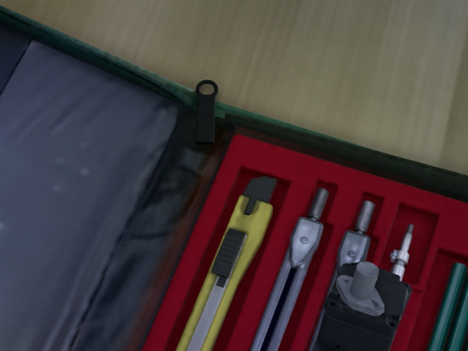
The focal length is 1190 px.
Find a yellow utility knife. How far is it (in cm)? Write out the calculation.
Pixel: (198, 329)
Endpoints: (213, 259), (245, 272)
Apparent size = √((245 - 213)² + (272 - 259)²) = 35 px
Physical size ≈ 1.6 cm
Depth = focal length × physical size / apparent size = 1190 × 1.6 / 35 = 54.4 cm
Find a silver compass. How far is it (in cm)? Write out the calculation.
Pixel: (295, 264)
Endpoints: (280, 267), (305, 276)
Apparent size = √((305 - 280)² + (276 - 267)²) = 27 px
Physical size ≈ 1.2 cm
Depth = focal length × physical size / apparent size = 1190 × 1.2 / 27 = 52.9 cm
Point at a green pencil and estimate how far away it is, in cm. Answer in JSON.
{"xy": [451, 345], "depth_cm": 51.6}
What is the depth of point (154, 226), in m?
0.55
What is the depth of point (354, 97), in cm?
59.7
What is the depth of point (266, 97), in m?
0.60
